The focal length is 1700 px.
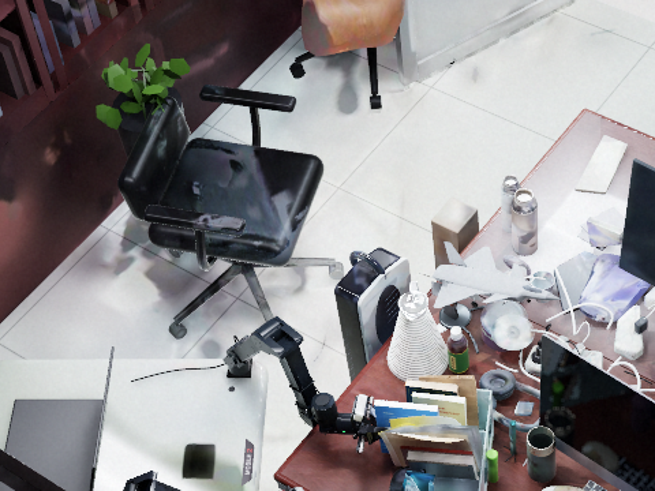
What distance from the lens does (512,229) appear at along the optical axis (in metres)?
4.846

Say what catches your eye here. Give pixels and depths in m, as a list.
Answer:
- grey model airplane (486,278): 4.572 m
- wheeled black office chair (254,203): 5.490 m

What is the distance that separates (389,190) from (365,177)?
11.2 centimetres

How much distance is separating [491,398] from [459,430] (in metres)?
0.277

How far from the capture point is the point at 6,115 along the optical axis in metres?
5.636

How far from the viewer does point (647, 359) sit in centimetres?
461.8

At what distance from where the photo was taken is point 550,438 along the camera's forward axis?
14.263ft

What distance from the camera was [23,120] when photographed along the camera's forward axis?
5577mm

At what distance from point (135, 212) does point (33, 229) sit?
59.9cm

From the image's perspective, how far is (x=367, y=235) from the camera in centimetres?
602.0

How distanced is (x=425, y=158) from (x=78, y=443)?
2122mm

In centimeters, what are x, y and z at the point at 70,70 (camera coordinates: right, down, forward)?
(-86.1, -58.7, 567.3)

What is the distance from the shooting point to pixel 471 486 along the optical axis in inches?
168.08

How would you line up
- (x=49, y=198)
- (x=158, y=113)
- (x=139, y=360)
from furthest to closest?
(x=49, y=198), (x=158, y=113), (x=139, y=360)

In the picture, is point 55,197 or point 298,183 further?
point 55,197

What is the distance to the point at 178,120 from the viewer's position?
18.296 ft

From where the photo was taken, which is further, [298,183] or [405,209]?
[405,209]

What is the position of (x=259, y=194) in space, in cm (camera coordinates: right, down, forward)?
(-22.0, -16.6, 551.5)
